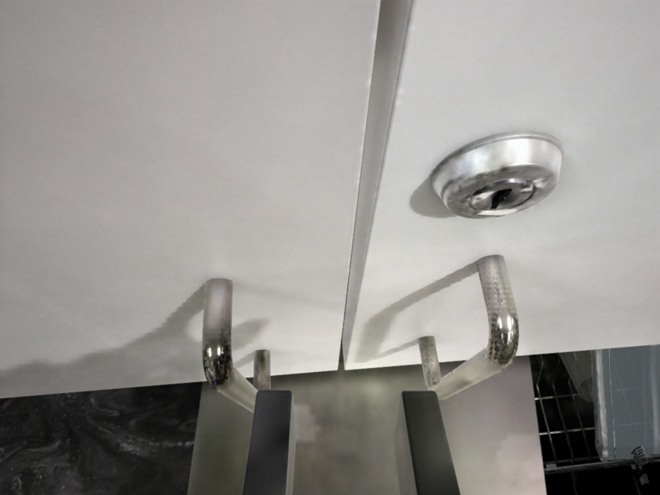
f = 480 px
Q: Checking: how far is the spot at [470, 53] from my camera right now in millimetres? Leave out the unit.
A: 66
Q: How far is the spot at [36, 321] from where the picture was taken in millimetres? Leave out the unit.
A: 159
Q: Depth to the spot at [605, 223], please. Give it in millimetres. Leave out the unit.
A: 123
Q: Report the depth value at the spot at [363, 479]. Give it in millimetres. Leave out the unit.
A: 293
Q: Which is nearer to us in this shot, the spot at [218, 353] or the spot at [469, 136]?
A: spot at [469, 136]
Q: Please estimate how far the spot at [470, 53] lies from the spot at [36, 321]. Give it in millimetres. Leave out the unit.
A: 158
Q: What depth does the camera see the spot at [629, 286] at in millimetres? Leave out the unit.
A: 179
